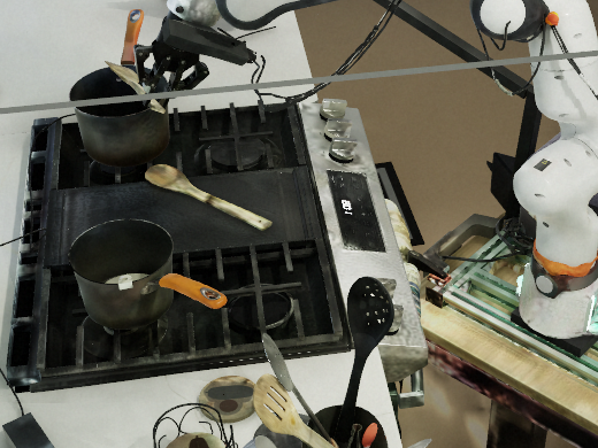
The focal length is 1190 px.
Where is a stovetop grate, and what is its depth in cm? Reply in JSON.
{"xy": [329, 288], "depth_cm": 202.7}
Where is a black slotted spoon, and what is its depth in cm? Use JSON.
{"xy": [370, 340], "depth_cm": 162.7}
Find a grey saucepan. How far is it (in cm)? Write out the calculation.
Position in the image: (124, 246)
Edges: (133, 219), (157, 320)
Size in the image = sqrt((157 - 133)**2 + (320 - 219)**2) = 104 px
Real size ~ 18.0 cm
Distance from the camera = focal length * real size / size in the image = 1190 * 18.0 / 104 = 206.0 cm
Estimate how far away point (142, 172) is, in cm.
238.4
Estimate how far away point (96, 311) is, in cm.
194.4
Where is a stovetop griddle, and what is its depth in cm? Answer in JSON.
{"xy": [282, 199], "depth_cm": 224.6}
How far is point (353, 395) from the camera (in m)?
1.648
